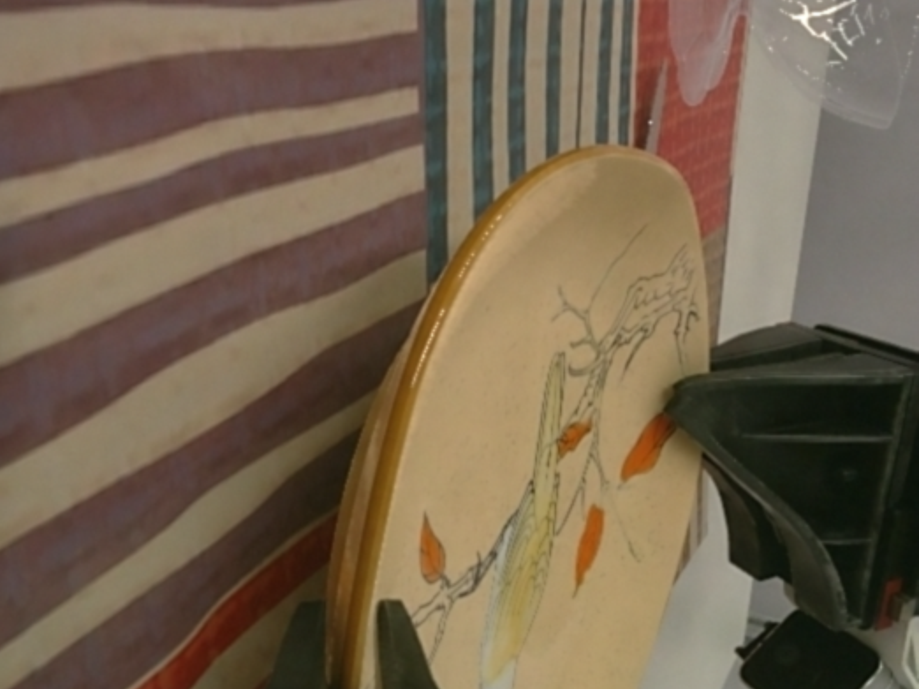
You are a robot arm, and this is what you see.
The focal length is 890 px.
Input: Say whether the arm needs to shift left or right to align with the clear glass cup at (814, 20).
Output: right
Input: What advance is still needed to bring the fingertips level with the clear glass cup at (814, 20) (centimetres)?
Output: approx. 19.7cm
